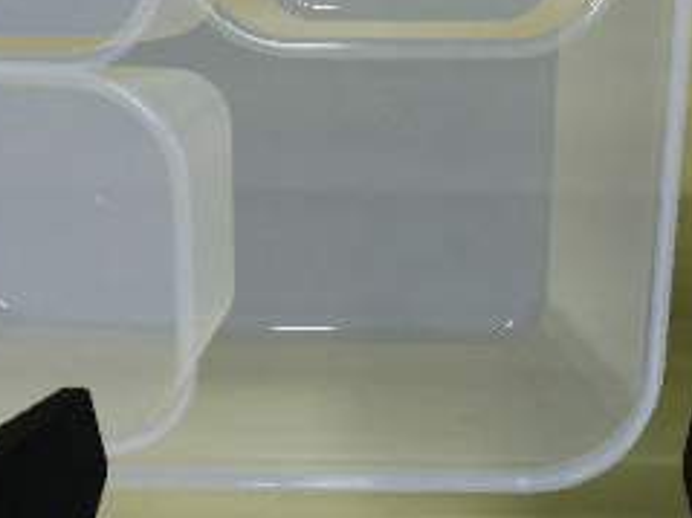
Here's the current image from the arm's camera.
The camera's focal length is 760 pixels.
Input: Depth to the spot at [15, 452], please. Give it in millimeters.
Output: approximately 79 mm
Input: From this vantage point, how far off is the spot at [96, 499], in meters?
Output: approximately 0.099 m
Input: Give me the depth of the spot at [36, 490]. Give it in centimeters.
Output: approximately 8.4 cm
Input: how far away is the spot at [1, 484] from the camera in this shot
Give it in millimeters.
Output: approximately 77 mm
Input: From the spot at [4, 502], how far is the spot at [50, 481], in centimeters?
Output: approximately 0.9 cm
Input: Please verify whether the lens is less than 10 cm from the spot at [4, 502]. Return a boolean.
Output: true
